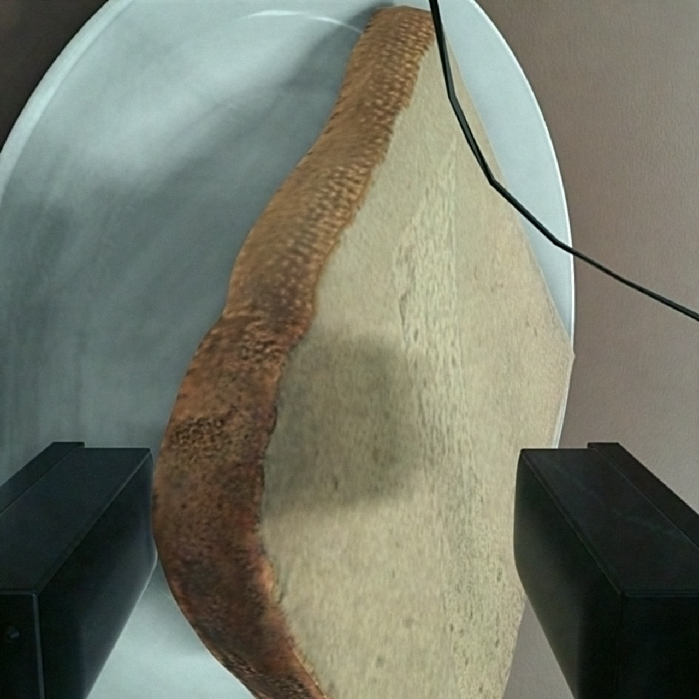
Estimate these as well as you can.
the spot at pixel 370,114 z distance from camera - 156 mm
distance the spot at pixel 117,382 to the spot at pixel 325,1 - 91 mm
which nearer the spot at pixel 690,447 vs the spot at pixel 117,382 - The spot at pixel 117,382
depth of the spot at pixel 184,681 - 171 mm
